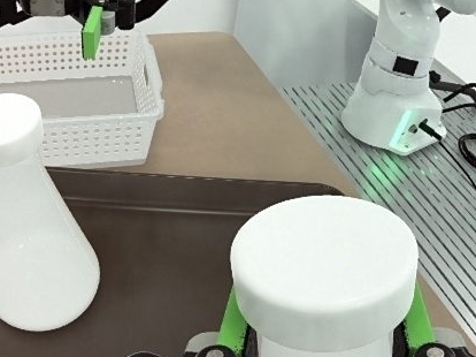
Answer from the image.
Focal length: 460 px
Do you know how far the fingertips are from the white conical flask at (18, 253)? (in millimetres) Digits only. 219
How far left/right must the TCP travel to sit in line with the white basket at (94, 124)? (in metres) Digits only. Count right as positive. -0.214
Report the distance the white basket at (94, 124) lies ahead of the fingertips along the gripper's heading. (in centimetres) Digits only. 24.7
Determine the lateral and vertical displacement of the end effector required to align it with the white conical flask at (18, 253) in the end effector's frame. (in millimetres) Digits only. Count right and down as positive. -199, 47
